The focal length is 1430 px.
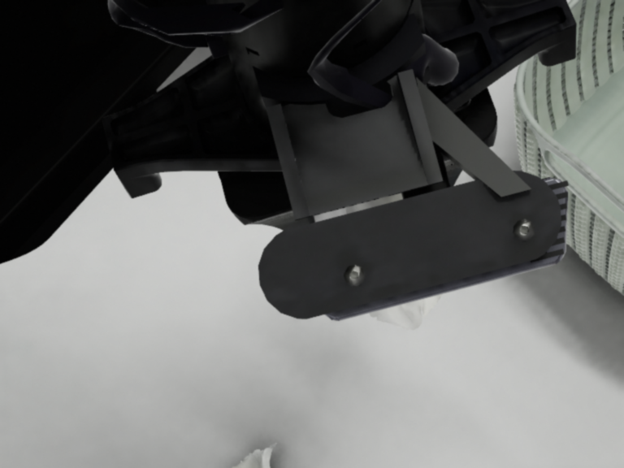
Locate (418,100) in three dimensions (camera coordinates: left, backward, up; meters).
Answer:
(-0.027, -0.372, 0.035)

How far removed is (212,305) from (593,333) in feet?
0.567

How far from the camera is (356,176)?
1.220ft

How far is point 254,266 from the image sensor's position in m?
0.665

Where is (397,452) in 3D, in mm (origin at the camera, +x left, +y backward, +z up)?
(-37, -623, -95)

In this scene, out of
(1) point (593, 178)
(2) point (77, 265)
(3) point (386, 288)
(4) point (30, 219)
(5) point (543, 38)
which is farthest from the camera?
(4) point (30, 219)

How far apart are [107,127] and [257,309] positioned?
9.12 inches

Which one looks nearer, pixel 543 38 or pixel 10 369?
pixel 543 38

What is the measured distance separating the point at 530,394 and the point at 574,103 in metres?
0.141

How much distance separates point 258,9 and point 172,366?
0.322m

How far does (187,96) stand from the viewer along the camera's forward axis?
17.21 inches

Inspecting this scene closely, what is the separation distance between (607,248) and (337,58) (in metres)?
0.263

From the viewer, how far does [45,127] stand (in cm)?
127.9

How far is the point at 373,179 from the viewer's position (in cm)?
37.1

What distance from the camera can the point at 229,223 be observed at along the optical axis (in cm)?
67.5

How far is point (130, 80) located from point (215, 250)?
0.654 meters

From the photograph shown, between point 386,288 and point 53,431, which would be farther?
point 53,431

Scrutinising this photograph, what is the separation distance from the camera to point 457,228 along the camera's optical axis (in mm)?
368

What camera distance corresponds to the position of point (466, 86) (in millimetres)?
423

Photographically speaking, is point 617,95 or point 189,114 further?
point 617,95

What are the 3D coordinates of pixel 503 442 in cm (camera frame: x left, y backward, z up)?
(-8.3, -62.2, -9.0)

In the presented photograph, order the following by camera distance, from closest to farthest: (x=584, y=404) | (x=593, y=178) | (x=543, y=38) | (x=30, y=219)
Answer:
(x=543, y=38), (x=593, y=178), (x=584, y=404), (x=30, y=219)

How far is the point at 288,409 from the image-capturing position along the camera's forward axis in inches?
24.96
